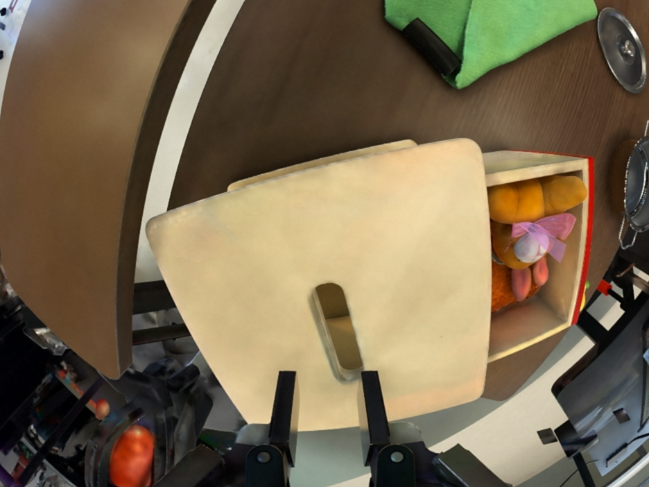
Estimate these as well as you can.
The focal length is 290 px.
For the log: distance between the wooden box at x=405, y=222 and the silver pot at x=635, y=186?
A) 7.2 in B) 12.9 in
B
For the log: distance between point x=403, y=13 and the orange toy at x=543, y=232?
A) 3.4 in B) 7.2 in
B
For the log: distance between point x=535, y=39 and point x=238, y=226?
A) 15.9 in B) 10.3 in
B
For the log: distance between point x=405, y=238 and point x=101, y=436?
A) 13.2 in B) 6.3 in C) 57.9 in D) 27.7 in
D
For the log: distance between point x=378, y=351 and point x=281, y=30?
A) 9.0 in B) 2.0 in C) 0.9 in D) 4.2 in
A
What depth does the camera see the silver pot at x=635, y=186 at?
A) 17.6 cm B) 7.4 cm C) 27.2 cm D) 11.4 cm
A
